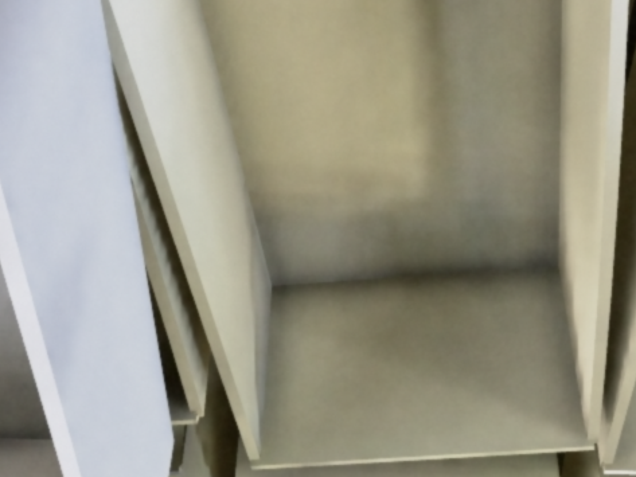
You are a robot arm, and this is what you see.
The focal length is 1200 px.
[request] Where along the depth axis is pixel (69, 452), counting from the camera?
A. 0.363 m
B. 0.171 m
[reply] B
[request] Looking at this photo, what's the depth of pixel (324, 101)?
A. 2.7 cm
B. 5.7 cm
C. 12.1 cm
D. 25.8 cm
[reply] D
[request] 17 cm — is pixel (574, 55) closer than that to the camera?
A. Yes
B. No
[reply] B
